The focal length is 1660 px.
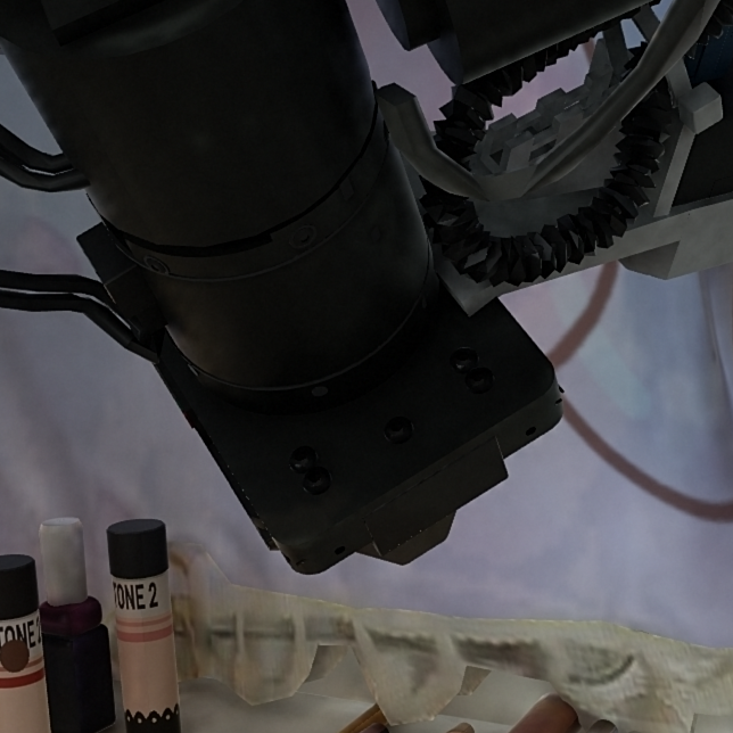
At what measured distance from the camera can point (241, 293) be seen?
0.991 ft

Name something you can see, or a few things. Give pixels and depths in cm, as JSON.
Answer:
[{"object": "pink beige cosmetic container", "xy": [149, 658], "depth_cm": 55.2}]

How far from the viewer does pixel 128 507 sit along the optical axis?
2.028ft

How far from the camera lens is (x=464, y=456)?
32.6 centimetres

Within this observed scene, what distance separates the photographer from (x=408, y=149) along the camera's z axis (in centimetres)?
28.6

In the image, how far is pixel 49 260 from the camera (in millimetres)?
601

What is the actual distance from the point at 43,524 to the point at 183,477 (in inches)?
2.25

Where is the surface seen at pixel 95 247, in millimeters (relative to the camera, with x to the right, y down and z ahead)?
(-51, -22, 314)

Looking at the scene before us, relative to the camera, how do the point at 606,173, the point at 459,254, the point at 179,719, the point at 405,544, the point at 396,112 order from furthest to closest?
the point at 179,719 → the point at 405,544 → the point at 606,173 → the point at 459,254 → the point at 396,112

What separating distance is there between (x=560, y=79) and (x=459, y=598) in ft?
0.548

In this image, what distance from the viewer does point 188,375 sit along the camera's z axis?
34.9 cm

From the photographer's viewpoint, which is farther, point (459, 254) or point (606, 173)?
point (606, 173)

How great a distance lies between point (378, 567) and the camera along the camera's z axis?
0.540m

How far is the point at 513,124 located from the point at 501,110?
16.2 cm

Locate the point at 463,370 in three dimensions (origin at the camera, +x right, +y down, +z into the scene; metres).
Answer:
(0.019, 0.001, 0.331)

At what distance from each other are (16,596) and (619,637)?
188 mm

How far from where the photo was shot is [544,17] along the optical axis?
0.905 feet

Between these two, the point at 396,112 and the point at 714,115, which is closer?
the point at 396,112
